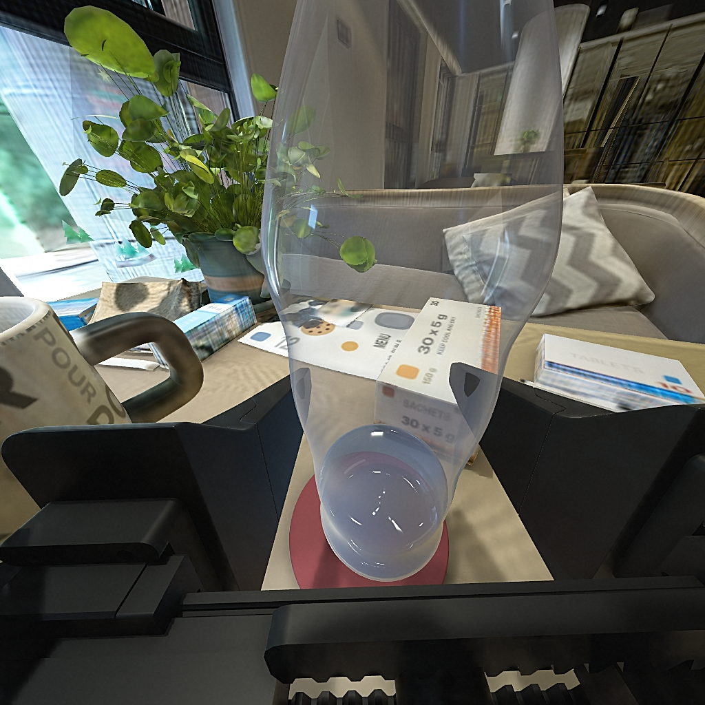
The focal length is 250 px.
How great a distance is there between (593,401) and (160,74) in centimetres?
60.2

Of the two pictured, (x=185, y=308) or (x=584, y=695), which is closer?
(x=584, y=695)

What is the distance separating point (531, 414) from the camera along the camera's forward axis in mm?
67

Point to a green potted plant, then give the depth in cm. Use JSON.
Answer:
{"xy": [237, 254], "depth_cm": 34.6}

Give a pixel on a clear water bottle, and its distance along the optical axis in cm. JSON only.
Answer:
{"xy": [392, 91], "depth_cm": 2.9}

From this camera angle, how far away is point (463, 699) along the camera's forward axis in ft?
0.092

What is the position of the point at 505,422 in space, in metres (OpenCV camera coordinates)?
(0.048, 0.022, 0.077)

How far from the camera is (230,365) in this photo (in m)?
0.282

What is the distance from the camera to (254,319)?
359mm

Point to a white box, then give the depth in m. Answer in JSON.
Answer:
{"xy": [647, 379], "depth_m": 0.203}

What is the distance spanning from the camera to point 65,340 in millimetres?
104

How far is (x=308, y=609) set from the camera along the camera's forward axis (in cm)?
2.7

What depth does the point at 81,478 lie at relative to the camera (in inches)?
1.59

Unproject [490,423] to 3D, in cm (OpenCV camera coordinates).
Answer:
(4.7, 2.4, 8.4)

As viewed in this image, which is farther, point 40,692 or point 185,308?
point 185,308

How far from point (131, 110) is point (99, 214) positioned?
0.123 metres

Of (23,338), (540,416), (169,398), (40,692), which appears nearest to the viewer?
(40,692)

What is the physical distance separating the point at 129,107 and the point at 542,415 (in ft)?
1.429

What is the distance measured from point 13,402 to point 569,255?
1.087m

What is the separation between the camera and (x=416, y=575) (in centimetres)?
12.3
